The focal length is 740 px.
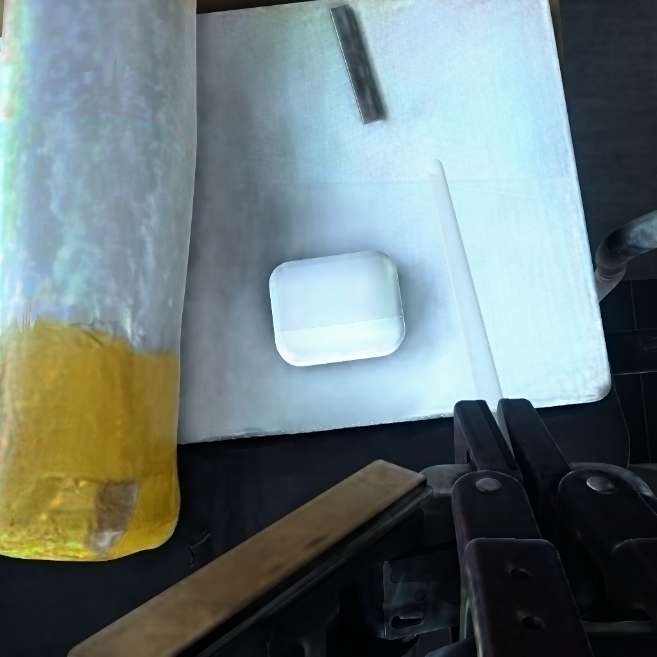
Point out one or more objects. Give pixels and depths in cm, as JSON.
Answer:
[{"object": "white earbud case", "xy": [341, 319], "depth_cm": 29.8}]

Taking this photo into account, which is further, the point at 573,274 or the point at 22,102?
the point at 573,274

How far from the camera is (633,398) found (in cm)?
93.1

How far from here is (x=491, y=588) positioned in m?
0.088

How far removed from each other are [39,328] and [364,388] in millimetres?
131

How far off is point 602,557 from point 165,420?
209mm

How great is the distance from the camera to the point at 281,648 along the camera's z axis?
94 millimetres

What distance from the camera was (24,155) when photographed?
272mm

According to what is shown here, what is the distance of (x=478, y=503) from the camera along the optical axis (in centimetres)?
11.5

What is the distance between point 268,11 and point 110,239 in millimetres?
151

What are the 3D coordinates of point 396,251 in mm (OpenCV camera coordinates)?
(30, -34, 324)

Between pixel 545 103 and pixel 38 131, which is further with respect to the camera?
pixel 545 103

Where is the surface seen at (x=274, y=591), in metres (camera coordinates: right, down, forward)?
(-0.007, 0.032, 0.091)

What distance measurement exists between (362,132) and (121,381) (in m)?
0.157

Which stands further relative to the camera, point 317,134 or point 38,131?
point 317,134

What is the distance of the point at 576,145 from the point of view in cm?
107.6

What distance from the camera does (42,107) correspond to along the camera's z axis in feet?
0.899

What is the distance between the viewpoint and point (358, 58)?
339 mm
